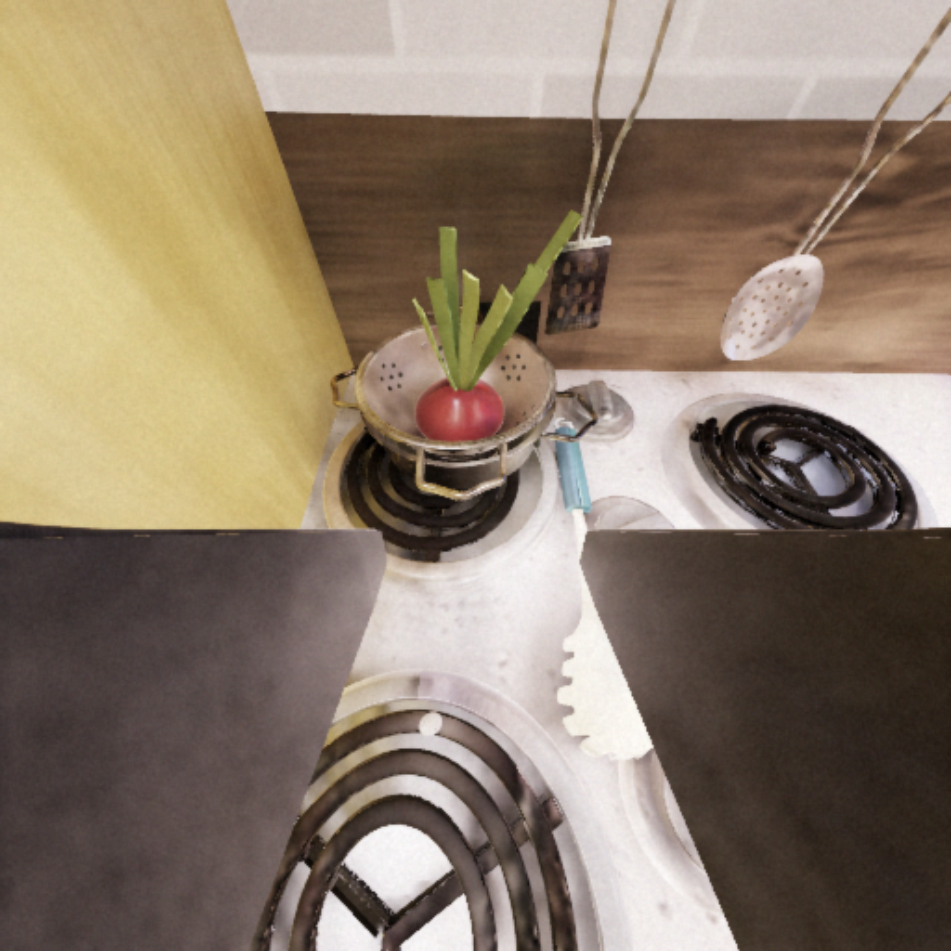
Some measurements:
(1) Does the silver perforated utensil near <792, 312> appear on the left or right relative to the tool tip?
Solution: Right
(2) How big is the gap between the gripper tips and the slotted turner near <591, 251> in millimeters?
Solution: About 152 mm
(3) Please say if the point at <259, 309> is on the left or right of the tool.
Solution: Left
